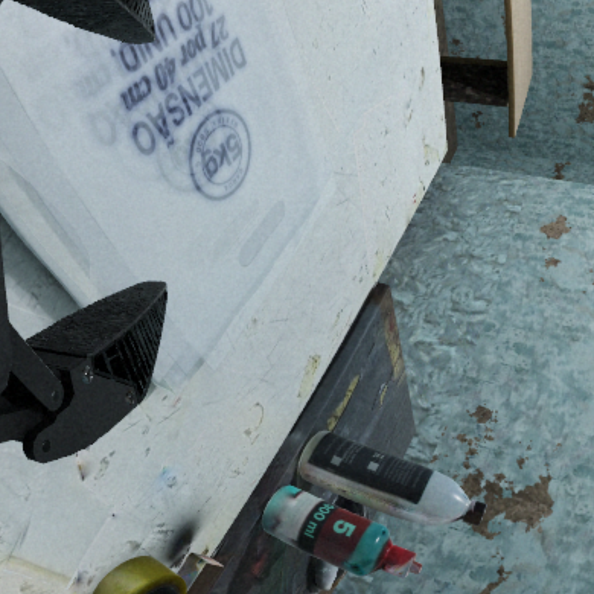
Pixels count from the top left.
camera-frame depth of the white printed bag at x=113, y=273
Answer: 34.0 centimetres.
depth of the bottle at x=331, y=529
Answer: 62.8 centimetres.
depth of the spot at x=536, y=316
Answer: 156.2 centimetres.
